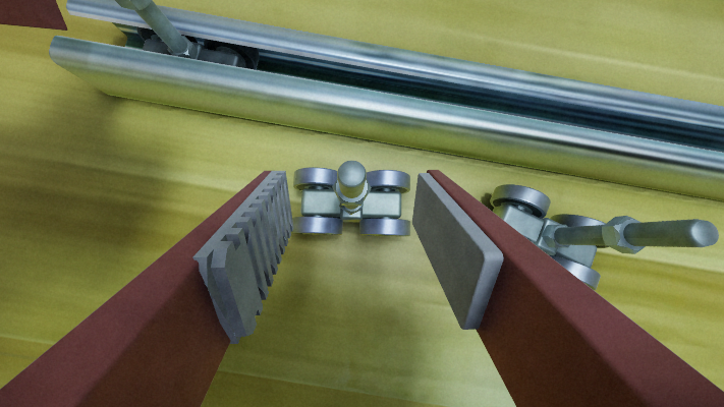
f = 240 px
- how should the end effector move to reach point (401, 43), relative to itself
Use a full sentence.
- For the tool tip to get to point (401, 43), move it 45 millimeters right, 65 millimeters up and 172 millimeters forward.
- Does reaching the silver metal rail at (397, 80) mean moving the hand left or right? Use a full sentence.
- The lateral correction needed for the silver metal rail at (397, 80) is to the right.
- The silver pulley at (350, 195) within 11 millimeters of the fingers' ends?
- no
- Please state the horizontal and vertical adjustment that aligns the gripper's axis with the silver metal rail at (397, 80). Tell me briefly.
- Move the gripper 39 millimeters right and 36 millimeters up.
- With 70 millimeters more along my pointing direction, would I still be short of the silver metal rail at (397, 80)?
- yes
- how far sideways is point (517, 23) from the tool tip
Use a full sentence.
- The left-right offset of point (517, 23) with respect to the end effector is 148 millimeters right.
